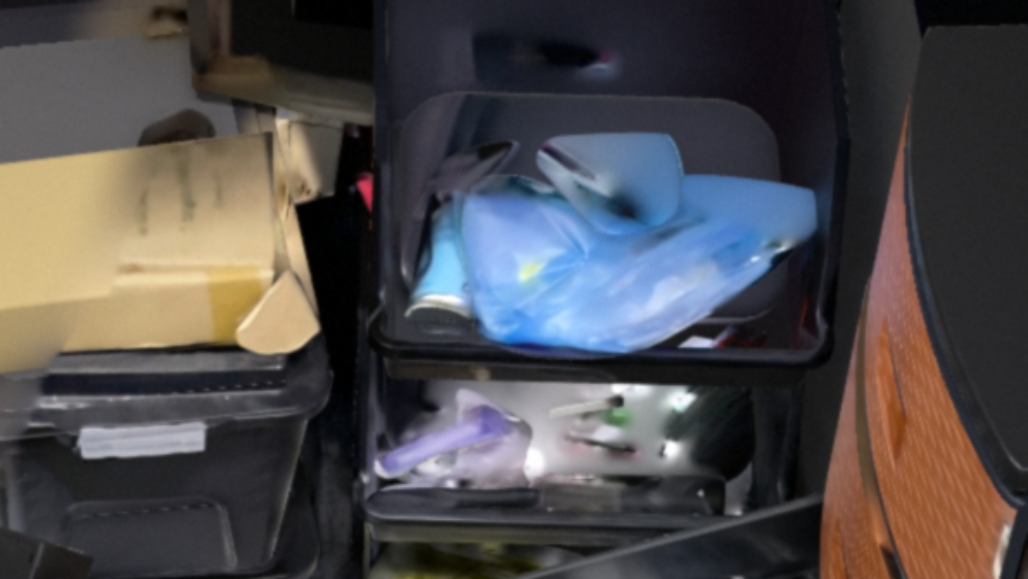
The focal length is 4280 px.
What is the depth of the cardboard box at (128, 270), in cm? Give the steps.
Real size ≈ 17.2 cm
Edges: (119, 148), (135, 355)
Size in the image = √((135 − 119)² + (355 − 148)²) = 208 px
Depth = focal length × real size ÷ size in the image = 4280 × 17.2 ÷ 208 = 353.9 cm
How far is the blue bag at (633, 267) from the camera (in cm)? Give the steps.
Real size ≈ 25.0 cm
Edges: (466, 267), (777, 267)
Size in the image = 777 − 466 = 311 px
Depth = focal length × real size ÷ size in the image = 4280 × 25.0 ÷ 311 = 344.1 cm
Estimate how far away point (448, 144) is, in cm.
355.7
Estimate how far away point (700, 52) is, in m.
3.607
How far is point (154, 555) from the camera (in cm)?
356.7
